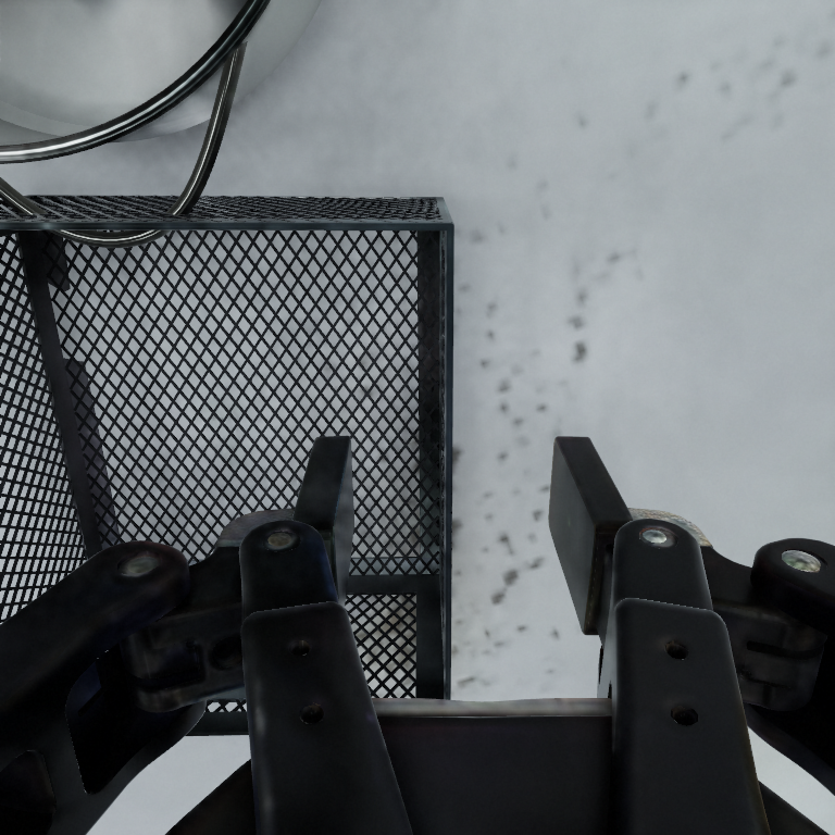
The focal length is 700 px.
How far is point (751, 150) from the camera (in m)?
0.164
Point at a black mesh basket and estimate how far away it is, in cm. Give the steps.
Location: (437, 398)
Opposite edges: (4, 445), (452, 448)
Size in the image = sqrt((452 - 4)^2 + (448 - 445)^2) = 448 px
True size ≈ 10.9 cm
Depth = focal length * true size / size in the image = 700 * 10.9 / 448 = 17.0 cm
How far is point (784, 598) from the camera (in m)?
0.093
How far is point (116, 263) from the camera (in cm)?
17.4
